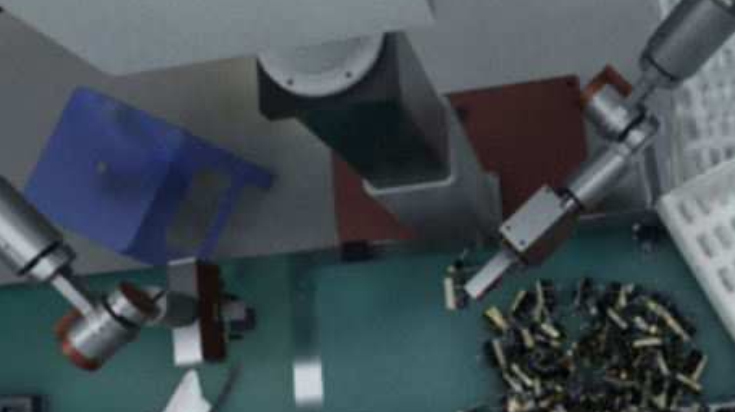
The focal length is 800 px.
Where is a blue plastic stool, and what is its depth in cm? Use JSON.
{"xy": [144, 175], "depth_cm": 176.1}
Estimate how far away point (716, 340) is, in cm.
122.9
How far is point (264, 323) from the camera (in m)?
1.351
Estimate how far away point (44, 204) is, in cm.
178.9
